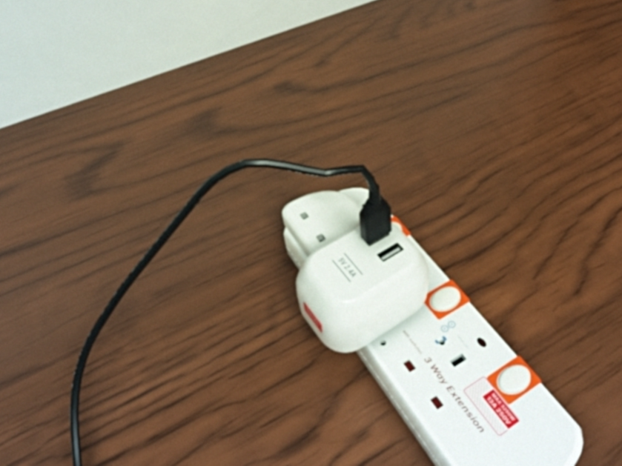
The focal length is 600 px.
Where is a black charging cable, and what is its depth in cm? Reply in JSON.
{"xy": [139, 270], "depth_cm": 27.3}
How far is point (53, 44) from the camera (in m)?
0.444
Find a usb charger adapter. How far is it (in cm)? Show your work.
Pixel: (379, 287)
Endpoints: (306, 320), (417, 247)
Apparent size = sqrt((417 - 306)**2 + (320 - 247)**2) = 133 px
Physical size ~ 6.7 cm
Depth = focal length * physical size / apparent size = 600 * 6.7 / 133 = 30.2 cm
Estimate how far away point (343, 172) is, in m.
0.262
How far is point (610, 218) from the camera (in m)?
0.397
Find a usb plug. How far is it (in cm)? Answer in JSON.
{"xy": [376, 224], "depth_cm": 29.2}
